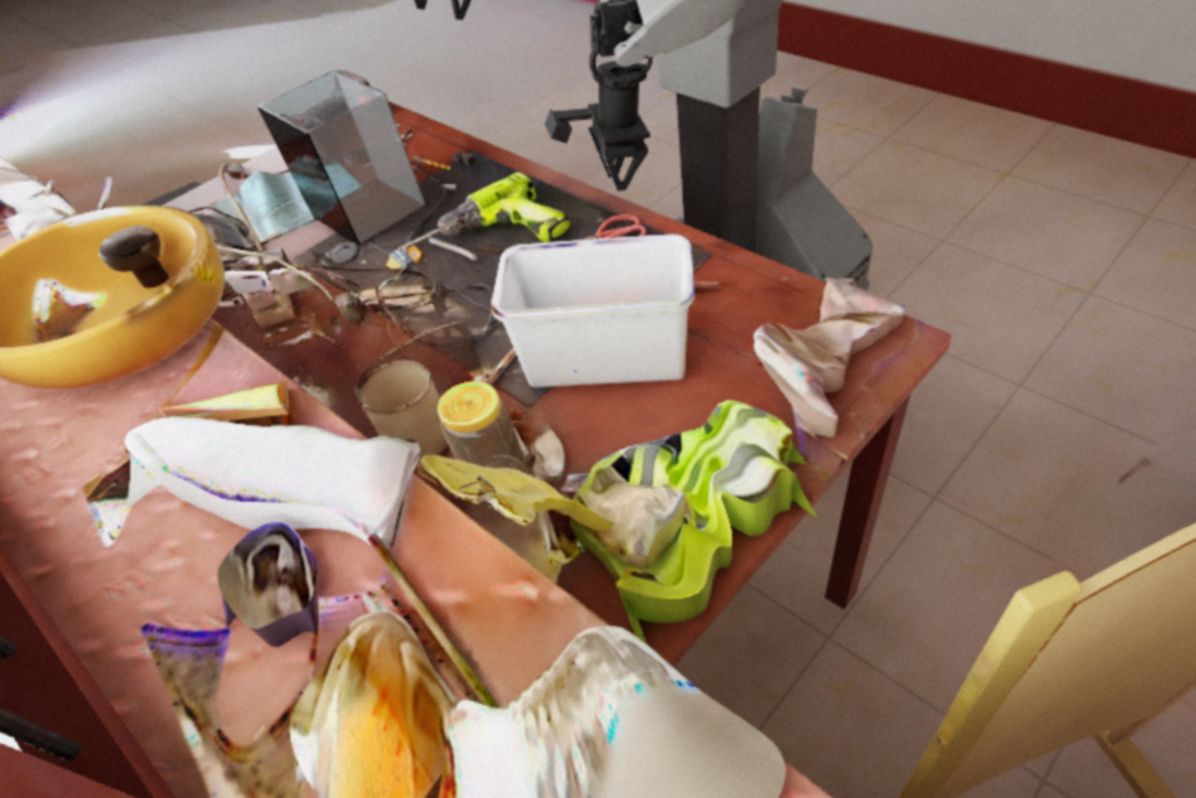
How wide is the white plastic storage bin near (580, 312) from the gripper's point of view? 23.8 centimeters
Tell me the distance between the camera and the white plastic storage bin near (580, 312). 88.7 centimeters
